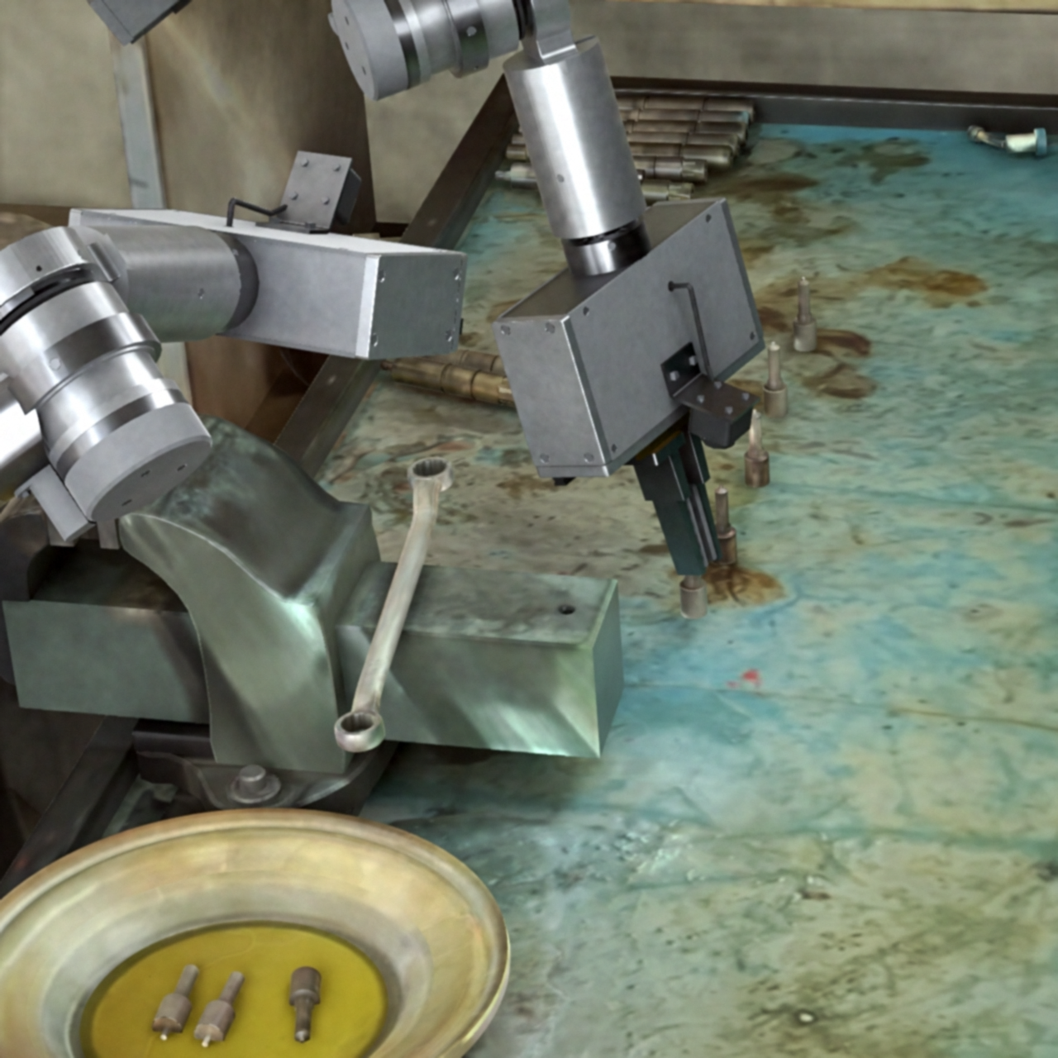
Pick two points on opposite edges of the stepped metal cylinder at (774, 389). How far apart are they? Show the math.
Real size ≈ 4.5 cm
Edges: (773, 342), (776, 418)
Size in the image = √((776 - 773)² + (418 - 342)²) = 76 px
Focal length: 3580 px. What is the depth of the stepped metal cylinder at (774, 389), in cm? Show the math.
Depth = focal length · real size / size in the image = 3580 · 4.5 / 76 = 212.0 cm
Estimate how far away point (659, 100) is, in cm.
237.5
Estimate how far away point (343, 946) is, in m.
1.614
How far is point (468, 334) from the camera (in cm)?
214.2
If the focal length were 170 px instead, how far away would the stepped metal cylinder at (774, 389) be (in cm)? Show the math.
Depth = focal length · real size / size in the image = 170 · 4.5 / 76 = 10.1 cm
